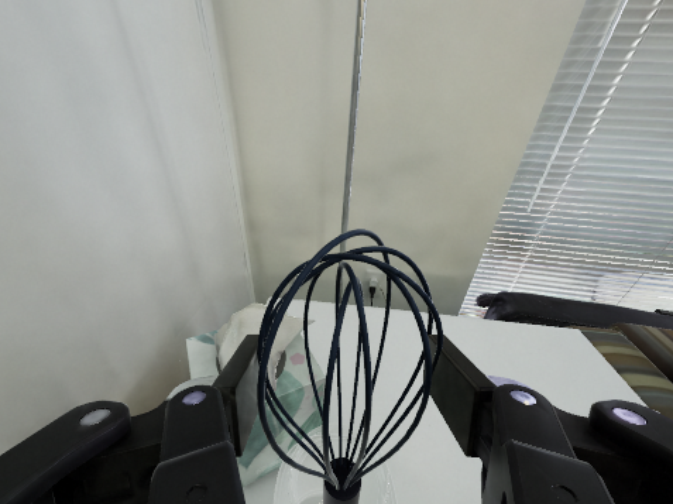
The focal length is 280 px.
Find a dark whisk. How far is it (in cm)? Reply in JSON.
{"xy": [340, 472], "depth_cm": 15.5}
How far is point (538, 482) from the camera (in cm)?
3.9
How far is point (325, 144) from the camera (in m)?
0.758
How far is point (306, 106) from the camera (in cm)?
71.3
